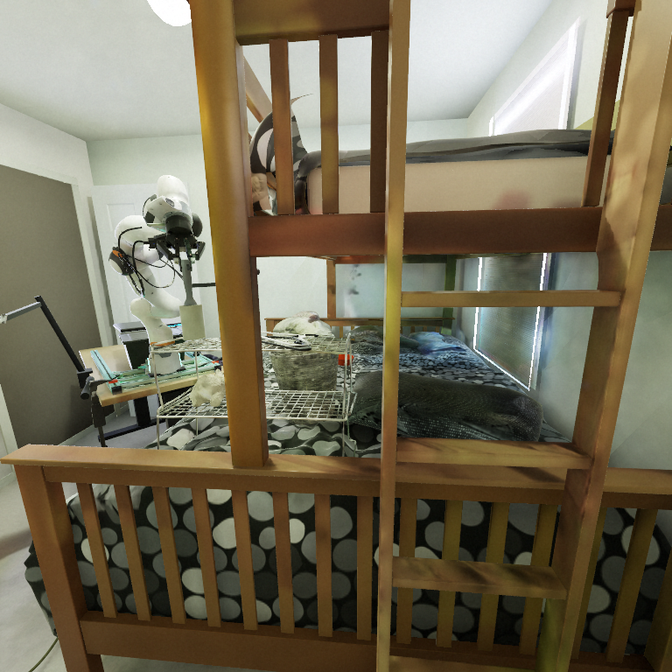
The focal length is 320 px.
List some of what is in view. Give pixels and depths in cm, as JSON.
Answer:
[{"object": "lint roller", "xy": [195, 326], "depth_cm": 92.9}, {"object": "white stuffed animal", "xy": [211, 389], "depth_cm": 95.7}]

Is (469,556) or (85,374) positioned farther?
(85,374)

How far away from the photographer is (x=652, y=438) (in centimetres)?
90.0

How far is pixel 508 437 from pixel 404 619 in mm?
552

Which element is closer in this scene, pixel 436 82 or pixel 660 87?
pixel 660 87

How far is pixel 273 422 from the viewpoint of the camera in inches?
47.33

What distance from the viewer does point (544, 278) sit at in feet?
4.494

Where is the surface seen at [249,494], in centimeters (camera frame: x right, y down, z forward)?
(-23.6, 43.6, 86.8)

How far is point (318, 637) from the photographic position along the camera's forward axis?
0.819m

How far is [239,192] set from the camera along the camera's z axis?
0.586 m

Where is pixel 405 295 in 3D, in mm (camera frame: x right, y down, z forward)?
(116, -68, 530)

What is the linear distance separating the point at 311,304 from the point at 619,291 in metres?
2.446

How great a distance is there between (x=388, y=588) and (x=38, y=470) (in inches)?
33.85

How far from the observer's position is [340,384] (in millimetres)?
1597

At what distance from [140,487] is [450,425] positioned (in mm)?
894

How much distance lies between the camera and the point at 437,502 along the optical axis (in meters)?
0.858

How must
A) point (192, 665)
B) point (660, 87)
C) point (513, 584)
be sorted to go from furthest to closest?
point (192, 665), point (513, 584), point (660, 87)

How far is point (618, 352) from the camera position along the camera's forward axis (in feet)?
1.685
